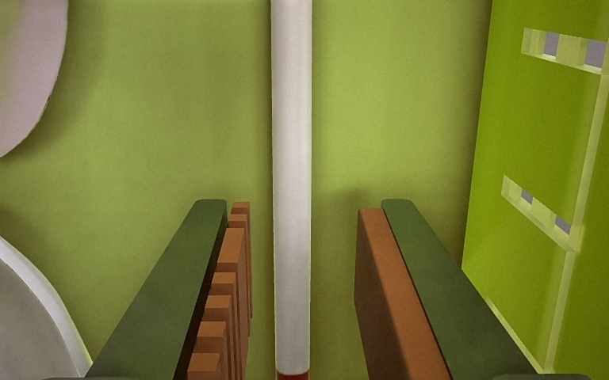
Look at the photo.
The horizontal offset in the image from the tool tip to point [153, 51] is 2.2 centimetres to the left.
In the tool frame, point [402, 58] is offset from the fingertips by 1.5 centimetres to the right, 2.3 centimetres up and 1.8 centimetres forward.
The gap from the gripper tips to point [357, 81] is around 2.8 centimetres.
Per the wrist feed, pointing the jaws at point [153, 51] needs a move up.
